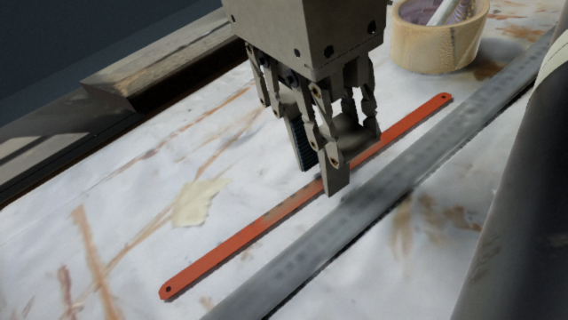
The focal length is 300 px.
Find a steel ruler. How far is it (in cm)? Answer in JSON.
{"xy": [365, 212], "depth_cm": 21.7}
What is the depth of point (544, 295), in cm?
8.5
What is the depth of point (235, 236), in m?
0.23
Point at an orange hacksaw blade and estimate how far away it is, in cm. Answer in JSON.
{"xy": [183, 282], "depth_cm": 21.0}
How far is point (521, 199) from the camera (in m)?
0.12
